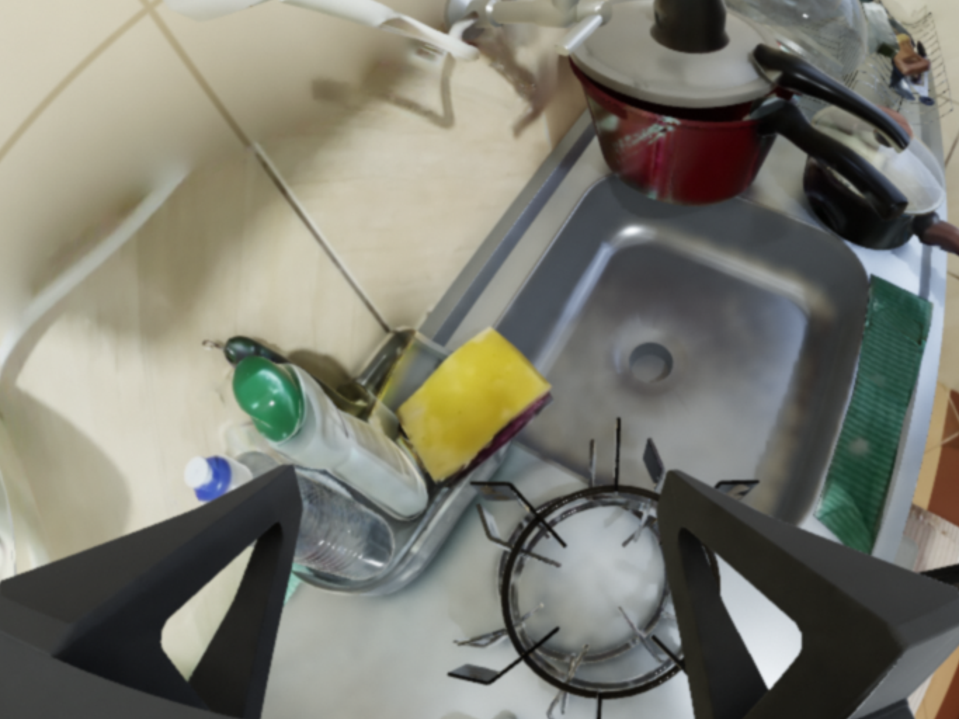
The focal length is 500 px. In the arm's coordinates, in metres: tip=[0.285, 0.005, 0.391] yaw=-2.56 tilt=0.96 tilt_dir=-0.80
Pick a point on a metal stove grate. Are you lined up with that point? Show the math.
Metal stove grate: pixel (663, 601)
Where the gripper would land if lowered vertically: (577, 573)
Error right in the picture ≈ 0.073 m
Error up in the picture ≈ -0.031 m
Picture right, in the arm's axes = (cos(yaw), sin(yaw)) = (cos(-2.56), sin(-2.56)) = (-0.836, -0.549)
Picture up, in the arm's axes = (-sin(yaw), cos(yaw)) = (0.549, -0.836)
Move = error right * picture right + error up * picture up = 0.073 * (-0.836, -0.549) + (-0.031) * (0.549, -0.836) = (-0.078, -0.014) m
New position = tip + move = (0.285, 0.005) + (-0.078, -0.014) = (0.207, -0.009) m
Distance to move = sqrt((-0.078)^2 + (-0.014)^2) = 0.079 m
Lined up (within 0.02 m)? 0.079 >= 0.02, so no
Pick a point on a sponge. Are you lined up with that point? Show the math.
Sponge: pixel (469, 407)
Where the gripper would land if lowered vertically: (577, 573)
Error right in the picture ≈ -0.074 m
Error up in the picture ≈ 0.130 m
Picture right, in the arm's axes = (cos(yaw), sin(yaw)) = (cos(-2.56), sin(-2.56)) = (-0.836, -0.549)
Picture up, in the arm's axes = (-sin(yaw), cos(yaw)) = (0.549, -0.836)
Move = error right * picture right + error up * picture up = -0.074 * (-0.836, -0.549) + 0.130 * (0.549, -0.836) = (0.133, -0.068) m
New position = tip + move = (0.285, 0.005) + (0.133, -0.068) = (0.418, -0.063) m
Distance to move = sqrt(0.133^2 + (-0.068)^2) = 0.149 m
Lined up (within 0.02 m)? 0.149 >= 0.02, so no
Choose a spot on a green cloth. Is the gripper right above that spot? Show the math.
Green cloth: pixel (854, 458)
Where the gripper would land if lowered vertically: (577, 573)
Error right in the picture ≈ 0.274 m
Error up in the picture ≈ 0.070 m
Picture right, in the arm's axes = (cos(yaw), sin(yaw)) = (cos(-2.56), sin(-2.56)) = (-0.836, -0.549)
Picture up, in the arm's axes = (-sin(yaw), cos(yaw)) = (0.549, -0.836)
Move = error right * picture right + error up * picture up = 0.274 * (-0.836, -0.549) + 0.070 * (0.549, -0.836) = (-0.191, -0.209) m
New position = tip + move = (0.285, 0.005) + (-0.191, -0.209) = (0.094, -0.204) m
Distance to move = sqrt((-0.191)^2 + (-0.209)^2) = 0.283 m
Lined up (within 0.02 m)? 0.283 >= 0.02, so no
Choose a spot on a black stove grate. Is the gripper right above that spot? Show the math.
Black stove grate: pixel (493, 493)
Where the gripper would land if lowered vertically: (577, 573)
Error right in the picture ≈ -0.047 m
Error up in the picture ≈ 0.050 m
Picture right, in the arm's axes = (cos(yaw), sin(yaw)) = (cos(-2.56), sin(-2.56)) = (-0.836, -0.549)
Picture up, in the arm's axes = (-sin(yaw), cos(yaw)) = (0.549, -0.836)
Move = error right * picture right + error up * picture up = -0.047 * (-0.836, -0.549) + 0.050 * (0.549, -0.836) = (0.067, -0.016) m
New position = tip + move = (0.285, 0.005) + (0.067, -0.016) = (0.352, -0.011) m
Distance to move = sqrt(0.067^2 + (-0.016)^2) = 0.069 m
Lined up (within 0.02 m)? 0.069 >= 0.02, so no
